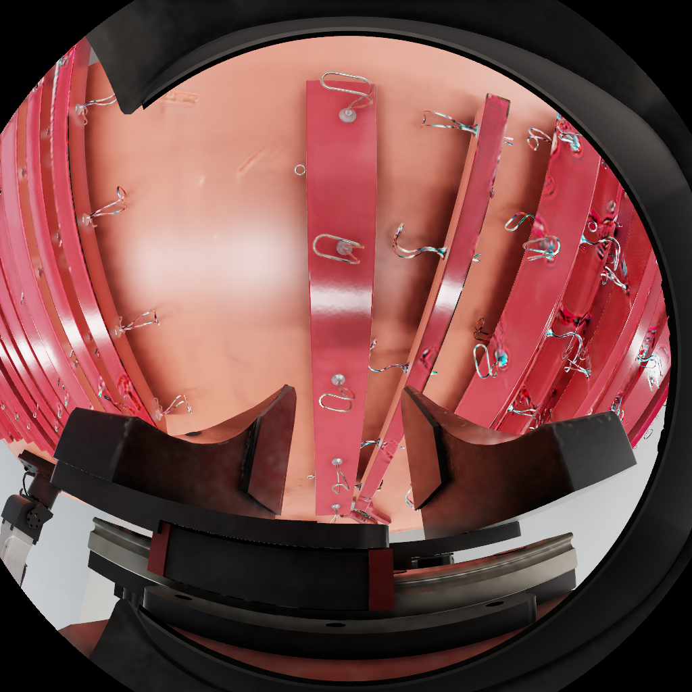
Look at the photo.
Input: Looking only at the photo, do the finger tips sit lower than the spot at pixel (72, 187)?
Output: Yes.
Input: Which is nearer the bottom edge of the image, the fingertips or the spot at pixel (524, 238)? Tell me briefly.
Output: The fingertips are closer to the bottom edge than the spot at pixel (524, 238).
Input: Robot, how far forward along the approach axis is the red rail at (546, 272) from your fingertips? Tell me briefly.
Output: The red rail at (546, 272): 2.4 in.
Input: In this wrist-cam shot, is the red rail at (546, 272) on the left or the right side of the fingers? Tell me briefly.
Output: Right, that's it.
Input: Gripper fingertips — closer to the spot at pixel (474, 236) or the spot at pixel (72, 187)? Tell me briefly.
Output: I'd say the spot at pixel (474, 236).
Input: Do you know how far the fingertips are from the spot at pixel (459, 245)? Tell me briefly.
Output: My estimate: 4.1 in.
